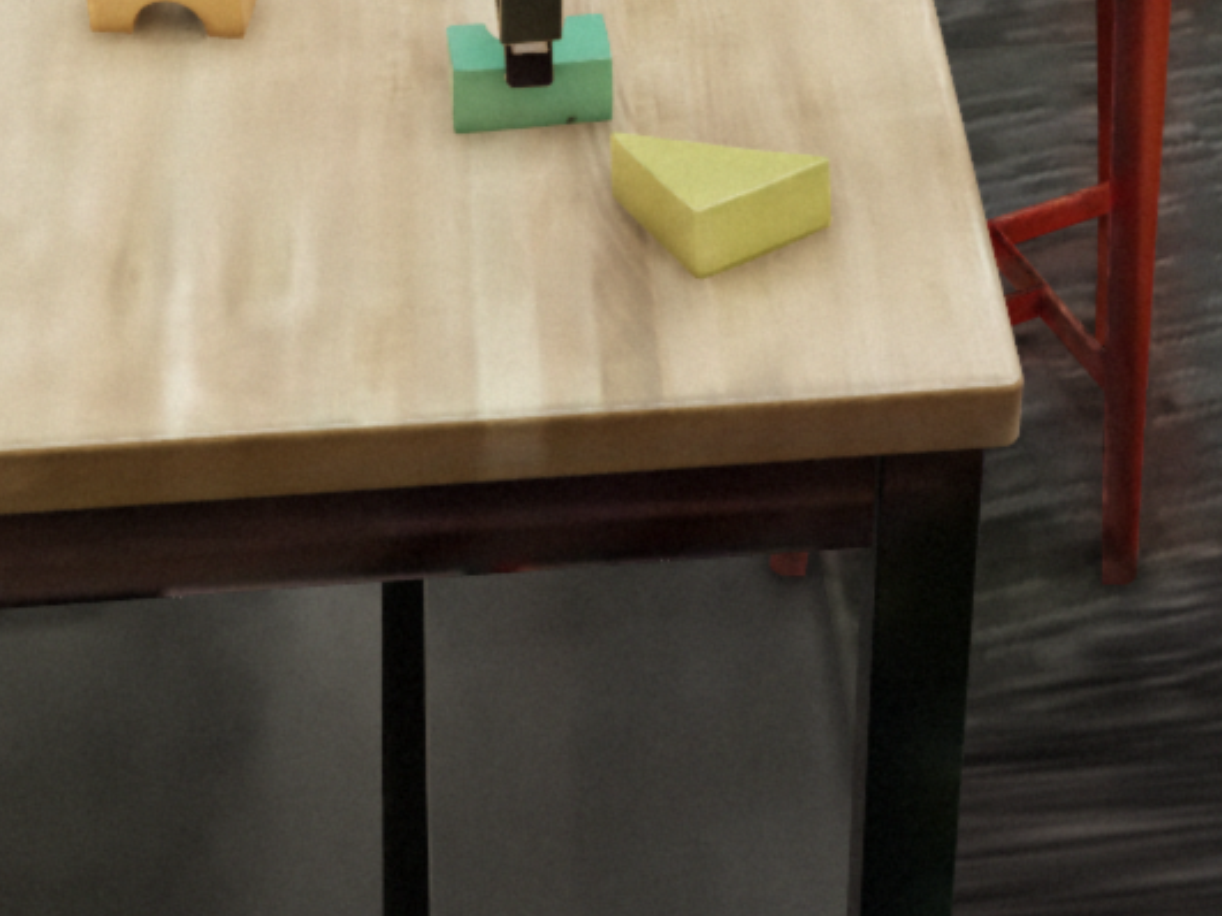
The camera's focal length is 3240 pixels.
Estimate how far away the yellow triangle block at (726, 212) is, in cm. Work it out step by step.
Physical size ~ 10.2 cm
Edges: (614, 199), (830, 225)
Apparent size = sqrt((830 - 614)**2 + (225 - 199)**2) = 218 px
Distance = focal length * physical size / apparent size = 3240 * 10.2 / 218 = 151.6 cm
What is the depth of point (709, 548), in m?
1.482
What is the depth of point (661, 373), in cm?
142.3
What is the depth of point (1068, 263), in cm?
305.0
